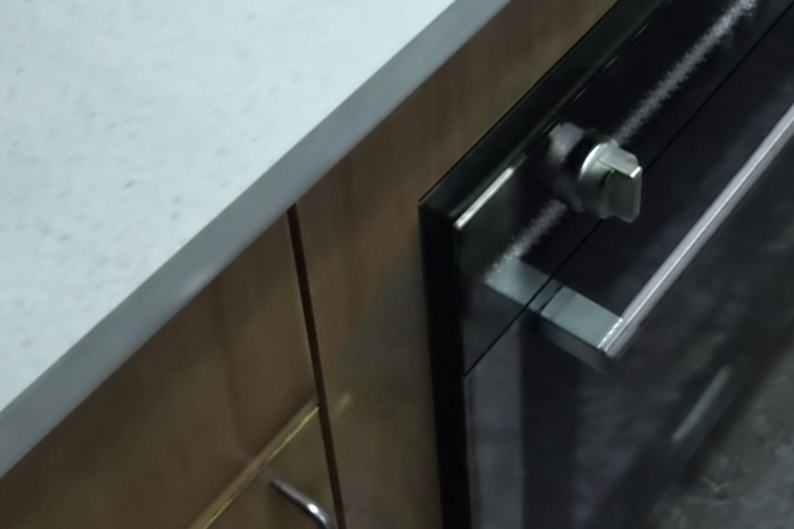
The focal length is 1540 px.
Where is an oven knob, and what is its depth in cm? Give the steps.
Pixel: (609, 180)
Opposite edges: (596, 216), (617, 142)
Size in the image = √((617 − 596)² + (216 − 142)²) = 77 px
Actual size ≈ 4.3 cm
Depth = focal length × actual size ÷ size in the image = 1540 × 4.3 ÷ 77 = 86.0 cm
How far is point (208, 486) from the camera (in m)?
0.695
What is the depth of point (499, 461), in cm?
92.5
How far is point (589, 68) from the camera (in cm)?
81.2
